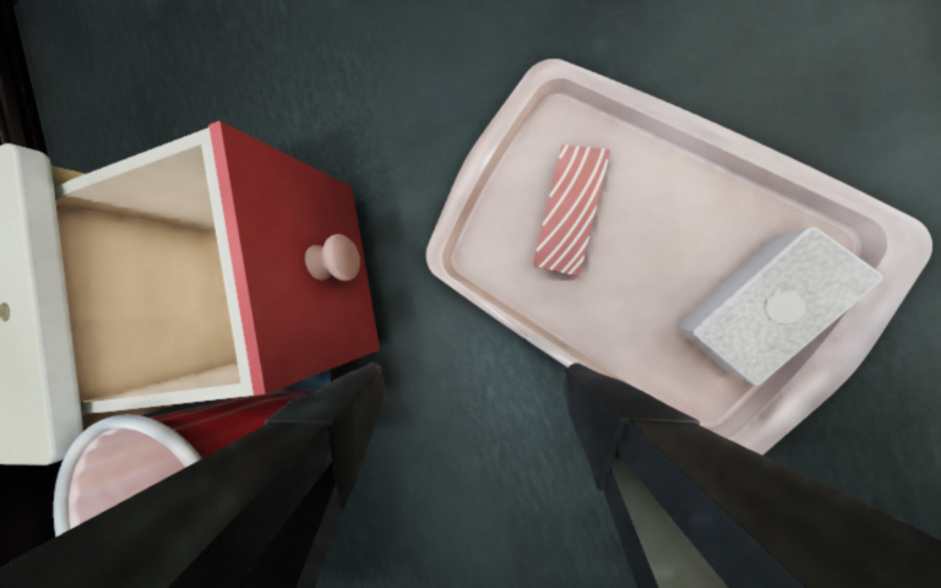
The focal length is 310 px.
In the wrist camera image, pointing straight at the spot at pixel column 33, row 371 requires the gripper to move down.
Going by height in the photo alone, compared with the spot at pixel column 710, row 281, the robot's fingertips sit lower.
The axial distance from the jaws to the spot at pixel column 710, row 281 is 3 inches.
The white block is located 6 inches from the end effector's fingertips.
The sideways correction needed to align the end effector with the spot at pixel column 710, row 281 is 5 inches to the right.
